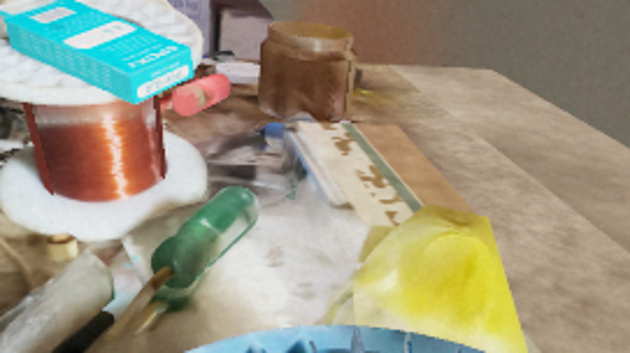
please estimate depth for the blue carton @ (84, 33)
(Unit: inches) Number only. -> 12.6
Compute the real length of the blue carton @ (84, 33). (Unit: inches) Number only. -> 4.1
